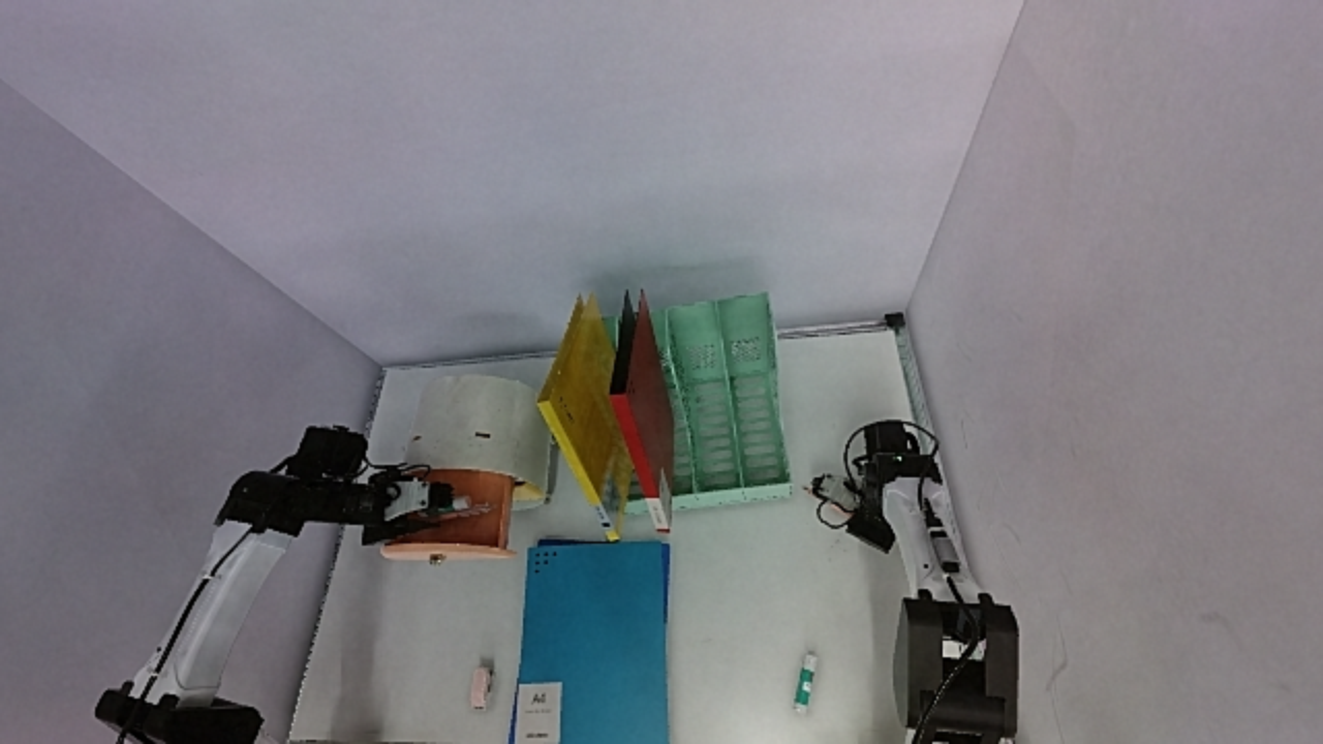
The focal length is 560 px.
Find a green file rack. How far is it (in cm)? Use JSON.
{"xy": [734, 321], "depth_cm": 93.2}
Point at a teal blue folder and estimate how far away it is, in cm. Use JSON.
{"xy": [600, 616], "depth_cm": 93.0}
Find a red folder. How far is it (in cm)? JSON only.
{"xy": [643, 443], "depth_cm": 75.6}
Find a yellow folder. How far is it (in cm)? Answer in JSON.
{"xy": [592, 428], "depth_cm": 82.0}
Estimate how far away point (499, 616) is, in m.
0.984
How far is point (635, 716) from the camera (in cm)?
86.2
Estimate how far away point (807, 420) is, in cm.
104.7
